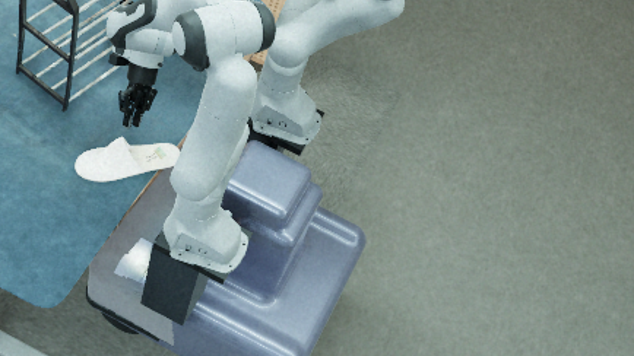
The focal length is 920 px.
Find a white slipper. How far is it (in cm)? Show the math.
Pixel: (123, 159)
Edge pixels: (76, 168), (173, 145)
Apparent span = √((173 − 76)² + (168 − 145)²) = 100 px
Actual span ≈ 28.0 cm
Distance from the camera = focal length × actual span / apparent span = 920 × 28.0 / 100 = 257.6 cm
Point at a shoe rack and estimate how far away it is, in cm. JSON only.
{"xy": [70, 57], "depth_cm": 236.2}
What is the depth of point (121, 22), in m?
2.134
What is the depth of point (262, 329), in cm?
273.9
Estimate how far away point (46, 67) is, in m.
2.605
